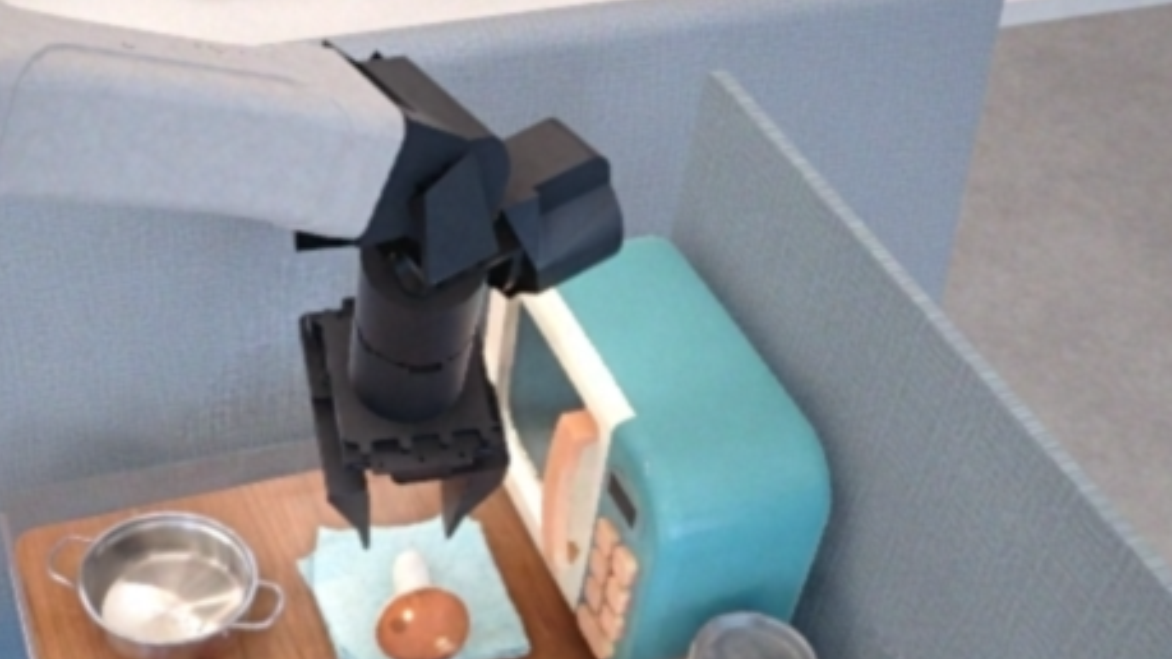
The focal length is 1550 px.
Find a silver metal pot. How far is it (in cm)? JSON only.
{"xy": [177, 568], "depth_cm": 90.4}
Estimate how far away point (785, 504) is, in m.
0.778
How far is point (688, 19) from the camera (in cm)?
96.5
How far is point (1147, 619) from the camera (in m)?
0.609
